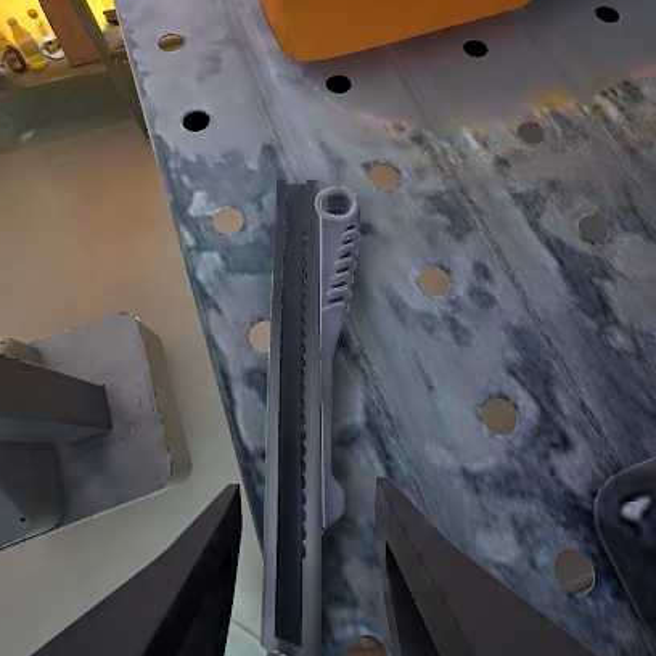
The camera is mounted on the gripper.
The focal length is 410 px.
Check whether the distance from the camera to the grey utility knife handle @ (299, 397) is below 3 in. Return a boolean. false
How much distance lies between the surface at (94, 333) and the grey utility knife handle @ (299, 397), point to point, in inches? Round it. 47 in
The surface at (615, 481) closer than 2 in to the lens? Return a boolean. false
How much farther off is the surface at (161, 471) than the surface at (301, 269), in inches? Round it. 35 in
How far does the surface at (179, 446) sit from the surface at (161, 471), in inches? Round it. 5 in
Of the surface at (179, 446) and the surface at (233, 510), which one is farther from the camera? the surface at (179, 446)
Given 1 in, is the surface at (409, 624) nearer the camera than that? Return a boolean. false
distance from camera to the surface at (94, 333), in inches? Round it. 44 in
